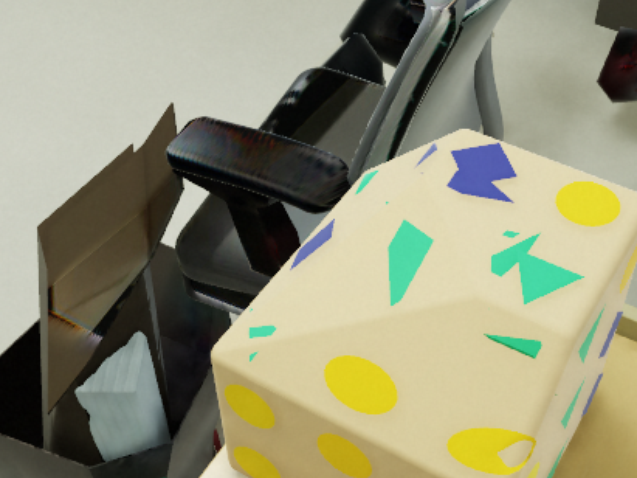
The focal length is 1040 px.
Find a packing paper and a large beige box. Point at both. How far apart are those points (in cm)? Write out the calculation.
Packing paper: at (127, 413), depth ≈ 145.8 cm
Large beige box: at (399, 381), depth ≈ 52.4 cm
Gap across the image ≈ 35.8 cm
Depth gap = 145.8 - 52.4 = 93.4 cm
Distance = sqrt(gap across the image^2 + depth gap^2) = sqrt(35.8^2 + 93.4^2) = 100.0 cm
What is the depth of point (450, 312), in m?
0.515
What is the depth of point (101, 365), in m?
1.411
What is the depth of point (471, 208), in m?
0.549
